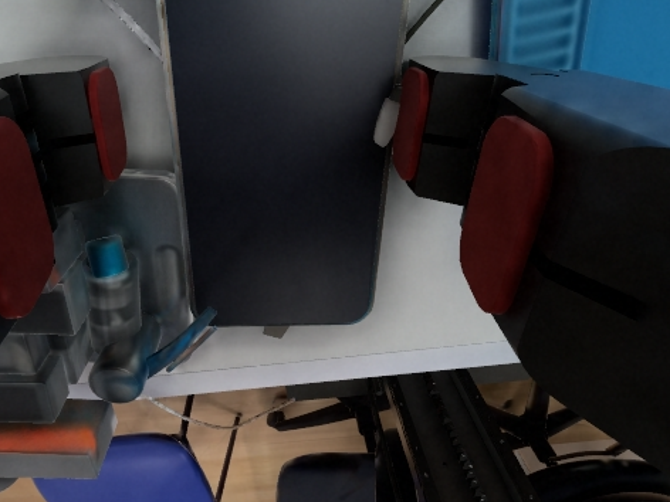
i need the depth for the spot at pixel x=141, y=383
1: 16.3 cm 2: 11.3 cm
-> 1
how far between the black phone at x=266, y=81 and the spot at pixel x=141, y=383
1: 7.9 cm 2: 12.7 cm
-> 2
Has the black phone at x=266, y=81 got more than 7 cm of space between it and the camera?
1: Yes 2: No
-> 1
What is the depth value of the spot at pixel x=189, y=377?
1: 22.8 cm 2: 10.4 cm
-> 1
